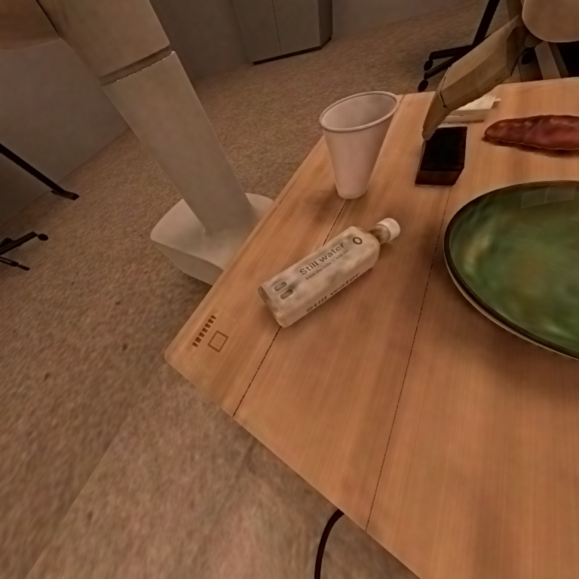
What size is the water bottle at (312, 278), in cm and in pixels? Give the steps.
True size ≈ 19.1 cm
Opposite edges: (269, 309), (387, 228)
Size in pixels = √((387 - 269)² + (309 - 228)²) = 143 px
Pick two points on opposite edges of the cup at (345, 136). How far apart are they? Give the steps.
True size ≈ 9.4 cm
Opposite edges: (322, 127), (380, 150)
Size in pixels = √((380 - 322)² + (150 - 127)²) = 62 px
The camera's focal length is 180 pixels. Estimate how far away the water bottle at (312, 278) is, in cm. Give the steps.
Distance = focal length · true size / size in pixels = 180 · 19.1 / 143 = 24.0 cm
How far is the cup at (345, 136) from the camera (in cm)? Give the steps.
Distance = focal length · true size / size in pixels = 180 · 9.4 / 62 = 27.3 cm
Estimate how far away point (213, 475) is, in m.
0.564
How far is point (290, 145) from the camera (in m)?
1.424
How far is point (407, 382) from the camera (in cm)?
19.5
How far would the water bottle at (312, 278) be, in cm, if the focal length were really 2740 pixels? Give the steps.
Distance = focal length · true size / size in pixels = 2740 · 19.1 / 143 = 366.0 cm
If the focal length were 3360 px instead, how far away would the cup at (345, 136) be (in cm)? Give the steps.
Distance = focal length · true size / size in pixels = 3360 · 9.4 / 62 = 509.4 cm
